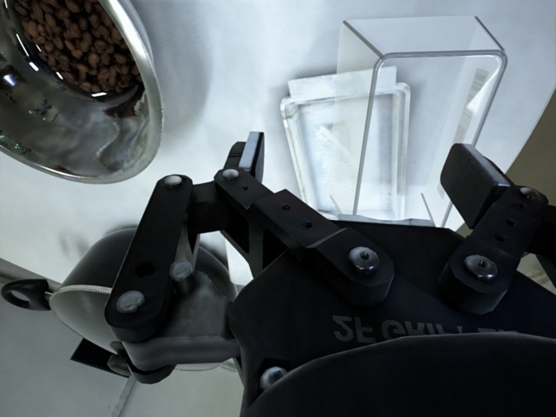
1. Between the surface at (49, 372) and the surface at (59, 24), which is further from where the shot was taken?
the surface at (49, 372)
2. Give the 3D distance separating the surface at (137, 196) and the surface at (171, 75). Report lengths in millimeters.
approximately 183 mm
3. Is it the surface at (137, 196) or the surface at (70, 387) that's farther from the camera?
the surface at (70, 387)
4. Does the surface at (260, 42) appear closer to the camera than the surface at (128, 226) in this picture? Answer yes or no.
yes
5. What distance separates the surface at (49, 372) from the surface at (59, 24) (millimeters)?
approximately 1191 mm
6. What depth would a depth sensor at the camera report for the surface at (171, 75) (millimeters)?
approximately 281 mm
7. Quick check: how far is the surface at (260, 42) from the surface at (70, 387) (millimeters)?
approximately 1256 mm
